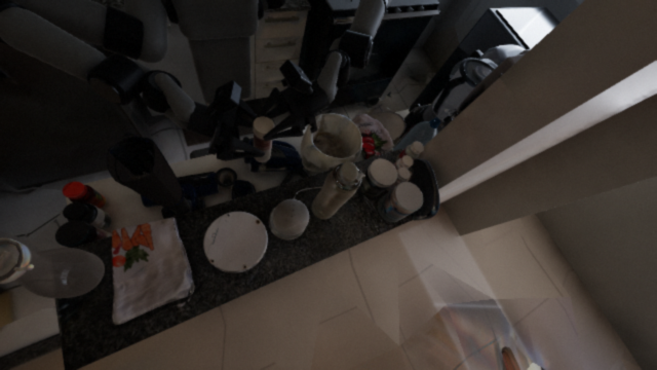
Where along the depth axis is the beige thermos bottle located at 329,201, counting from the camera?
About 25.5 inches.

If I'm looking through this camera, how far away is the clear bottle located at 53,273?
About 18.1 inches.

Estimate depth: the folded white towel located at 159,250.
About 24.8 inches.

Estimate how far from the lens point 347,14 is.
About 53.5 inches.

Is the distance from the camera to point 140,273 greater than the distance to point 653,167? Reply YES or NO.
NO.

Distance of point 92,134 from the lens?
About 51.4 inches.

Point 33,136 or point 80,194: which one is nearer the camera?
Point 80,194.

